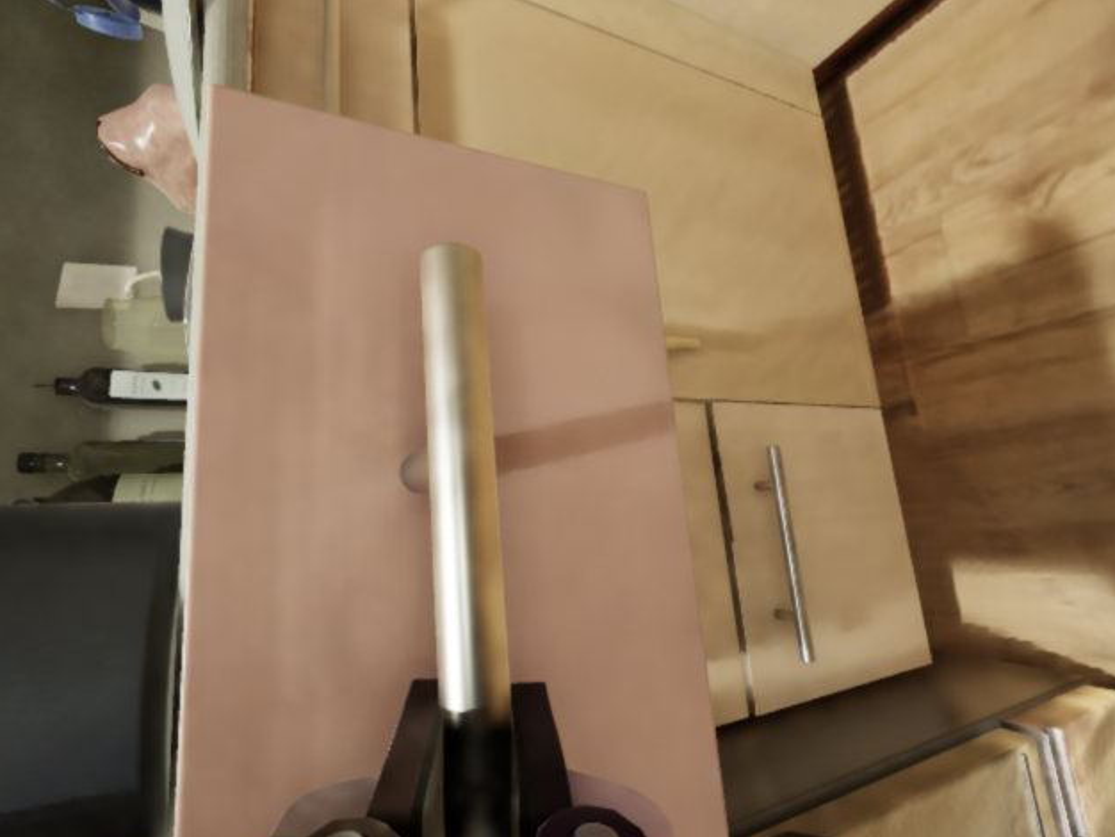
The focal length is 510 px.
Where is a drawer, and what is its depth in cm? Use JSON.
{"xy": [830, 490], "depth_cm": 56.1}
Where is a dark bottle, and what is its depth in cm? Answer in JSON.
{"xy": [114, 394], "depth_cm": 75.0}
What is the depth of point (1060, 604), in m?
0.575
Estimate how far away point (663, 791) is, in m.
0.127
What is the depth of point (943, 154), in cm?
68.3
